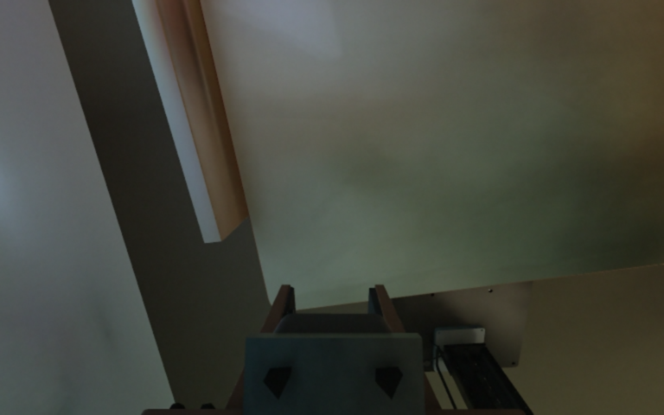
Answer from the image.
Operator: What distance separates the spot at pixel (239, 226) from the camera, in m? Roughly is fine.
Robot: 1.19 meters
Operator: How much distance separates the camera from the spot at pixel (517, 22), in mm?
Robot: 320 millimeters
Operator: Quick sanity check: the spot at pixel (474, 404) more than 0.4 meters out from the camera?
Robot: yes
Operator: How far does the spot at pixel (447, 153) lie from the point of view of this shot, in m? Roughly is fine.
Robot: 0.37 meters
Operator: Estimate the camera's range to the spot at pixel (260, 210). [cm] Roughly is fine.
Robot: 40 centimeters
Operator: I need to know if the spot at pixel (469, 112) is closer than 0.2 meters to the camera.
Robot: no
